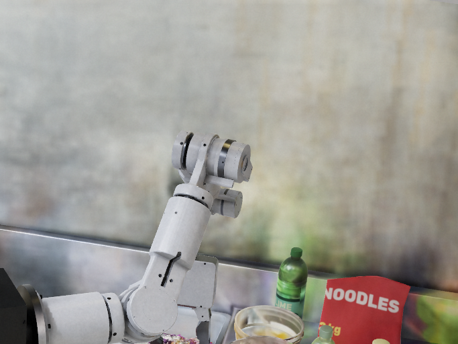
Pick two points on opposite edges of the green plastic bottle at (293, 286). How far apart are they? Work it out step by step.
Real size ≈ 7.5 cm
Endpoints: (276, 285), (305, 288)
Apparent size = √((305 − 276)² + (288 − 285)²) = 29 px
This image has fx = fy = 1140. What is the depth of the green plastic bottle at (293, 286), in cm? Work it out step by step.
Distance = focal length × real size ÷ apparent size = 1140 × 7.5 ÷ 29 = 294.8 cm
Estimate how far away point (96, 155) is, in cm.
304.0
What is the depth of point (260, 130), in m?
2.956
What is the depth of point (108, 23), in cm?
289.1
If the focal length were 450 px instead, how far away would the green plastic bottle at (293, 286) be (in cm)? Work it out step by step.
Distance = focal length × real size ÷ apparent size = 450 × 7.5 ÷ 29 = 116.4 cm
